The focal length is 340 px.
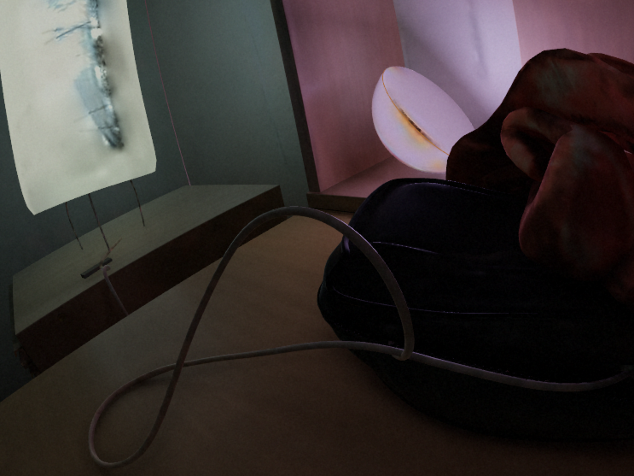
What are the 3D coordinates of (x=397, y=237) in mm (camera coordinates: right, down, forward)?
(42, -1, 176)

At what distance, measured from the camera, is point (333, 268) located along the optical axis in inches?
6.33

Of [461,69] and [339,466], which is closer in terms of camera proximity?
[339,466]

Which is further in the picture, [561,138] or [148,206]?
[148,206]

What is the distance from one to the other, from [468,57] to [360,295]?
1.591 ft

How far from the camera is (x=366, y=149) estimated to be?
1.462ft

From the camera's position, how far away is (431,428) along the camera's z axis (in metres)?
0.125

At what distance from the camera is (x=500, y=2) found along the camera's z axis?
37.4 cm

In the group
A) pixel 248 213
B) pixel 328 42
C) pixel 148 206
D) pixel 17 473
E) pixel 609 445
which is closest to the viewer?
pixel 609 445

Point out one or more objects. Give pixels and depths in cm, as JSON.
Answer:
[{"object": "paper lamp", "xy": [61, 156], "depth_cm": 38.9}, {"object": "white lamp", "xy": [414, 129], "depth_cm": 32.2}]

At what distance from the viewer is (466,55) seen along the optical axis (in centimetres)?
45.3

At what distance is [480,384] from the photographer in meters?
0.111

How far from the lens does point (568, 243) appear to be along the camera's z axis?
0.357 feet

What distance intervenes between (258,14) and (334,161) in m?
0.528

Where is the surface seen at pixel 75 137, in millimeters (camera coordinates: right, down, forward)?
(-346, -152, 393)

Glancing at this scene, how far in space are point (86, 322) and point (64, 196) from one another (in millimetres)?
191

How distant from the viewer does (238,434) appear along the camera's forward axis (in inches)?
5.46

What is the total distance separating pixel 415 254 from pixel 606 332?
0.097m
